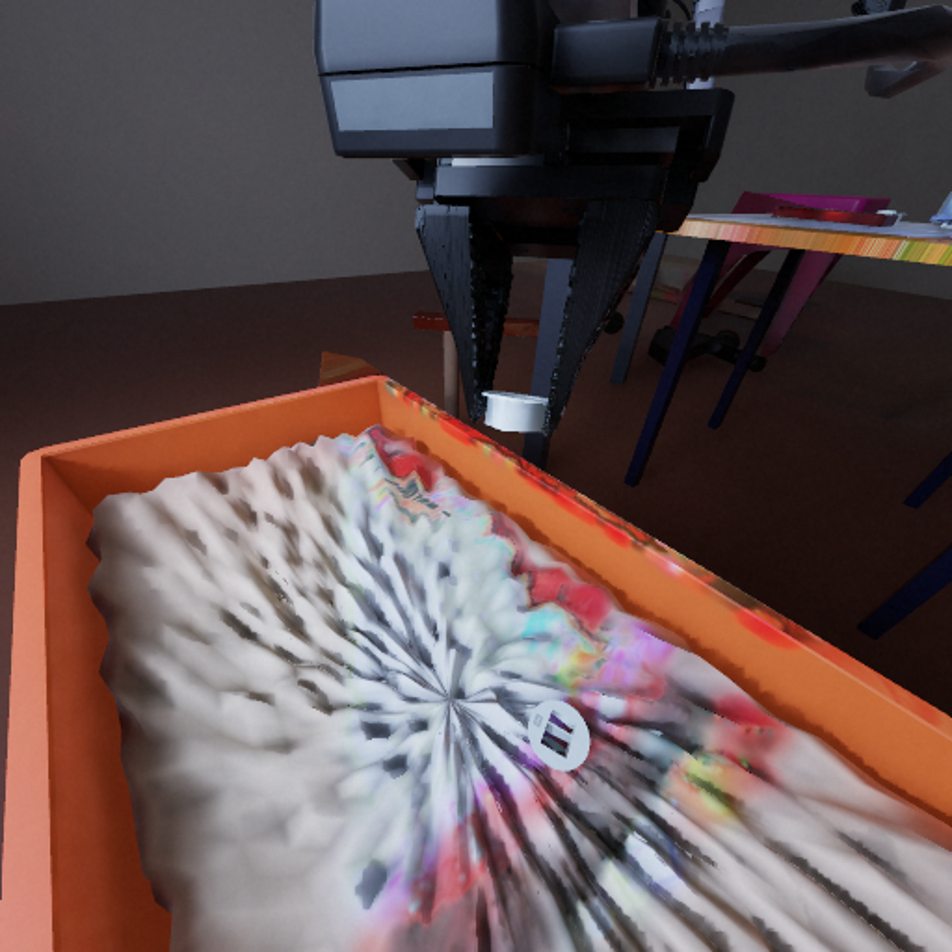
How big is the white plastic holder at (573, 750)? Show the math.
True span ≈ 3.3 cm
Edge pixels: (528, 736), (589, 736)
Apparent span = 589 − 528 = 61 px
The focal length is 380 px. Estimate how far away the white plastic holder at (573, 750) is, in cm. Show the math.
Depth = focal length × true span / apparent span = 380 × 3.3 / 61 = 20.6 cm
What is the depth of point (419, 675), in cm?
23.1
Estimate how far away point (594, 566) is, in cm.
31.9
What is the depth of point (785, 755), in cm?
20.6
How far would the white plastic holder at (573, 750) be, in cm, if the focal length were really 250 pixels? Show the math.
Depth = focal length × true span / apparent span = 250 × 3.3 / 61 = 13.5 cm
